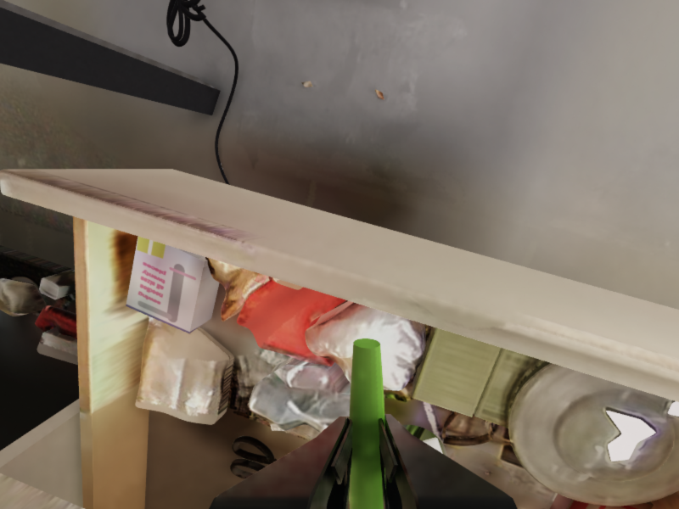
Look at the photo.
Query: Which horizontal and vertical shift centers the end effector on the scissors? I need it in mm. Spell it out.
Result: Left by one hundred thirty-two millimetres, down by one hundred sixty-nine millimetres.
Query: Distance of the translucent packet at (x=195, y=365) from the gripper fingertips? I need it in mm. Spell it out.
Result: Two hundred fifty-seven millimetres.
Query: Tell me how much farther the gripper must advance to line up with the scissors. I need it in mm. Spell it out.
Result: Two hundred five millimetres.
